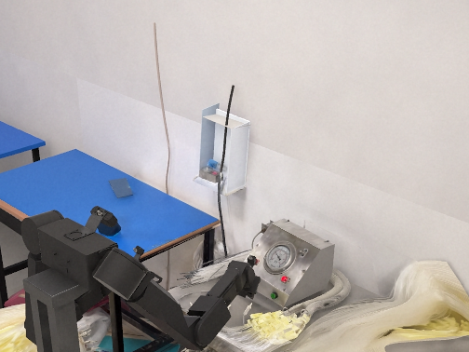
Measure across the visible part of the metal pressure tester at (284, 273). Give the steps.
Actual size: about 29.8 cm
Opposite edges: (271, 299), (307, 229)
Size in pixels = sqrt((307 - 271)^2 + (299 - 229)^2) = 79 px
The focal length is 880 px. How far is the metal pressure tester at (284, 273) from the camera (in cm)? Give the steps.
Depth = focal length * actual size / size in pixels = 880 * 29.8 / 79 = 331.9 cm
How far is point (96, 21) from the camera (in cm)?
413.8
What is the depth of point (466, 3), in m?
2.56
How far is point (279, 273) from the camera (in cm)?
312.6
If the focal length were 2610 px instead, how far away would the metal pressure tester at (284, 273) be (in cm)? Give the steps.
Depth = focal length * actual size / size in pixels = 2610 * 29.8 / 79 = 984.5 cm
